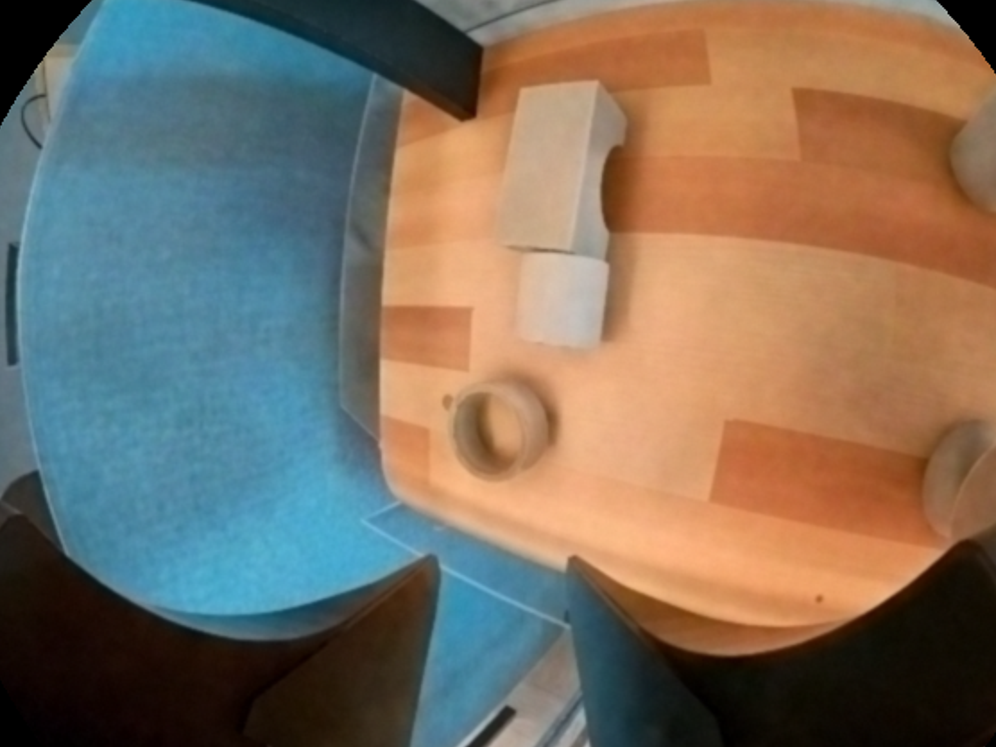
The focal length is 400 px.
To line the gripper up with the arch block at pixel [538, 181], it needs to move 1.1 centimeters right.
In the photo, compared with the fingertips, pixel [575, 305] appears higher.
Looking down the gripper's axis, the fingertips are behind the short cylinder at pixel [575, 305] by 4.3 centimeters.
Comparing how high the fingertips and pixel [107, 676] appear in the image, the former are higher.
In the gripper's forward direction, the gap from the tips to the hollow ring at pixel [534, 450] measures 4.6 centimeters.
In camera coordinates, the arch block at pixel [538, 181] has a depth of 11.2 centimeters.
